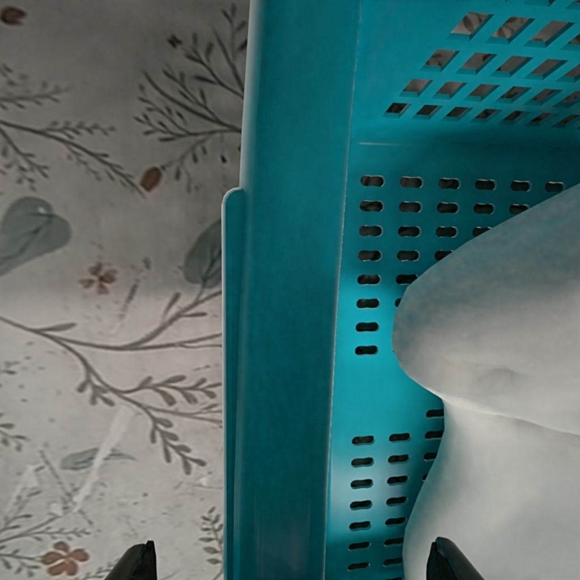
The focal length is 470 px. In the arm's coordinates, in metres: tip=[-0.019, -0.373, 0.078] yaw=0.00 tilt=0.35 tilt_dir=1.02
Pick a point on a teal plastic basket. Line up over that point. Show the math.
Teal plastic basket: pixel (375, 46)
Where the gripper would land: (244, 406)
Offset right in the image ≈ 0.027 m
Offset up in the image ≈ 0.110 m
Image right, in the arm's axes = (cos(yaw), sin(yaw)) = (cos(0.00), sin(0.00)) = (1.000, 0.000)
Image up, in the arm's axes = (-sin(yaw), cos(yaw)) = (0.000, 1.000)
Move = offset right × image right + offset up × image up = 0.027 × (1.000, 0.000) + 0.110 × (0.000, 1.000) = (0.027, 0.110) m
New position = tip + move = (-0.019, -0.373) + (0.027, 0.110) = (0.008, -0.263) m
Length of the move = √(0.027² + 0.110²) = 0.113 m
Already lined up (within 0.02 m)? 0.113 ≥ 0.02, so no
